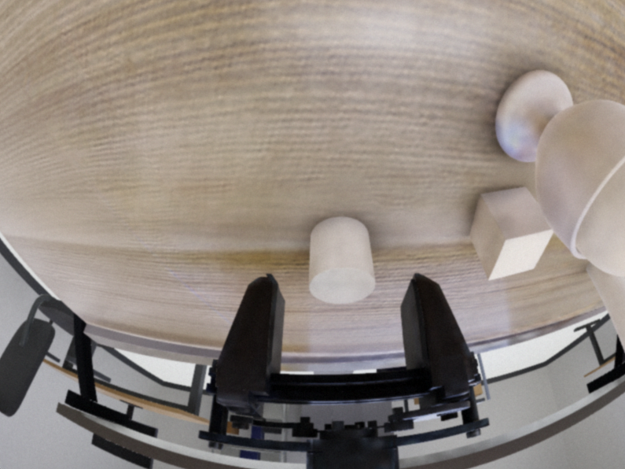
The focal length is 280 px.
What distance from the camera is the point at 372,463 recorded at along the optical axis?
0.064m

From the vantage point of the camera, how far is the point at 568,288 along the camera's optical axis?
7.56 inches

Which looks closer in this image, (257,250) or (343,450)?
(343,450)

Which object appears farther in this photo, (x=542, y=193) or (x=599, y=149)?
(x=542, y=193)

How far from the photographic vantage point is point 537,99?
7.2 centimetres

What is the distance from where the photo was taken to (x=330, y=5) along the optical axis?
6.5cm

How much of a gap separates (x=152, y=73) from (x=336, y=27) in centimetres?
6.7

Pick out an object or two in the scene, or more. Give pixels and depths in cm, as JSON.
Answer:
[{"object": "cube block", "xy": [516, 233], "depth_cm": 9.6}, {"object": "egg cup", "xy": [596, 140], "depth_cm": 4.1}, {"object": "small cylinder", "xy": [345, 242], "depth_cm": 11.8}]

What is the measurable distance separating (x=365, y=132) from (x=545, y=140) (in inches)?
2.50

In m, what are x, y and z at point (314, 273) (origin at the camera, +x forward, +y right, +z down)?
(0.114, 0.001, 0.016)

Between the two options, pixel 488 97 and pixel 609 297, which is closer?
pixel 488 97

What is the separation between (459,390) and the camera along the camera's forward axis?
7.5 centimetres

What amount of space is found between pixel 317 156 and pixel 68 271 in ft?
0.812

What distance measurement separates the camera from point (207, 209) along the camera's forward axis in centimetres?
12.8

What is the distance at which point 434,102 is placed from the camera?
0.285 feet

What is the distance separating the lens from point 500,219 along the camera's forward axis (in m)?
0.103

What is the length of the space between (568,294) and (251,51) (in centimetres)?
33.7

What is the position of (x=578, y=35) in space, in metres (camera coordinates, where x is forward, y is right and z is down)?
(0.054, 0.105, -0.076)
